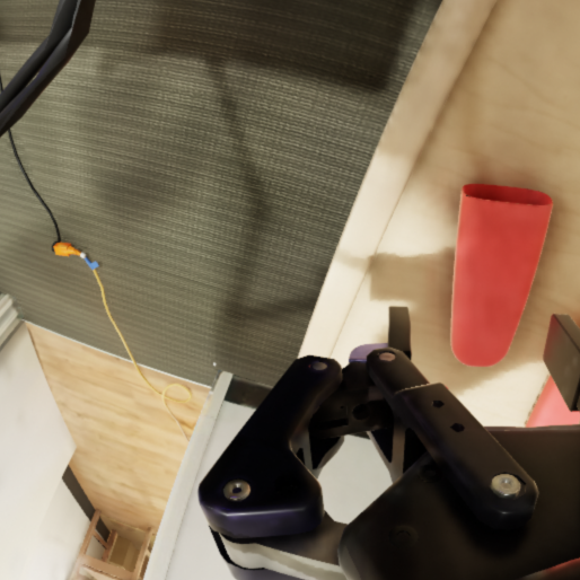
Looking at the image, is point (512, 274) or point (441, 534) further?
point (512, 274)

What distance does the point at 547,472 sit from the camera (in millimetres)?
70

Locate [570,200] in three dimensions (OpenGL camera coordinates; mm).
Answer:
(130, 46, -171)

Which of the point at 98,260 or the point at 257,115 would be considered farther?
the point at 98,260

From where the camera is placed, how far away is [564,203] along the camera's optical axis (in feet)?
0.569

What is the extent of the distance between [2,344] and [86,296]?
1.498 ft

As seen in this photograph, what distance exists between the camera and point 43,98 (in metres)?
0.956

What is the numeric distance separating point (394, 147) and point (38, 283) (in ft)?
4.965

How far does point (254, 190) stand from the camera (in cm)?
98.3

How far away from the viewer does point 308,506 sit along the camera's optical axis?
71 mm

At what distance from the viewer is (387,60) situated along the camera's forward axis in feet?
2.437

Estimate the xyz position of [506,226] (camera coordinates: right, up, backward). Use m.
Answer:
(0.092, 0.029, -0.169)

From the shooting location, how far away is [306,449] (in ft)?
0.327

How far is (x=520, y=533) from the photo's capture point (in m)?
0.058

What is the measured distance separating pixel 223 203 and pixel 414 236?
2.838 feet

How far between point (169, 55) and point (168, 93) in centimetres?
8.5

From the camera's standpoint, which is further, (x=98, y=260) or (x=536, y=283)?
(x=98, y=260)
